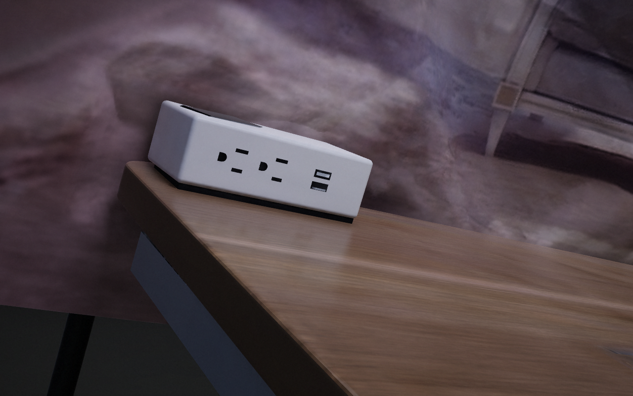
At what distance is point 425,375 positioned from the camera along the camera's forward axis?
0.271m

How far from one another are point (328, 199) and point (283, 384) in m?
0.254

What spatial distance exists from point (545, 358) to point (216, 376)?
0.153 m

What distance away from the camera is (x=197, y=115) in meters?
0.455

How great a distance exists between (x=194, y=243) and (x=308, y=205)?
153mm

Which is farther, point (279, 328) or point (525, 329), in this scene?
point (525, 329)

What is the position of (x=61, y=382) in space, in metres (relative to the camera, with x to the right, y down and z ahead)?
(-0.197, 0.142, 0.566)

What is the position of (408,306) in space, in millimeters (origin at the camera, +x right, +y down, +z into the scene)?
(45, 53, 359)

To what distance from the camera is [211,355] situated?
0.330 meters

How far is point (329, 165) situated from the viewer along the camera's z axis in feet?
1.661

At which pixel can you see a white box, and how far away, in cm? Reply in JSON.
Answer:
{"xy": [202, 157], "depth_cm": 46.1}

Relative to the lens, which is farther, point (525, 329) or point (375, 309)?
point (525, 329)

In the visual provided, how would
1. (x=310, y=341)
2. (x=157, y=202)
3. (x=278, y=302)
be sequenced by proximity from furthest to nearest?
(x=157, y=202) > (x=278, y=302) > (x=310, y=341)

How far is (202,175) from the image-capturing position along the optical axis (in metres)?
0.464

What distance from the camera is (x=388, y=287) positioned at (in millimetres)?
383

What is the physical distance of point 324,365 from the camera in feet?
0.825

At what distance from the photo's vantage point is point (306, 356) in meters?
0.260
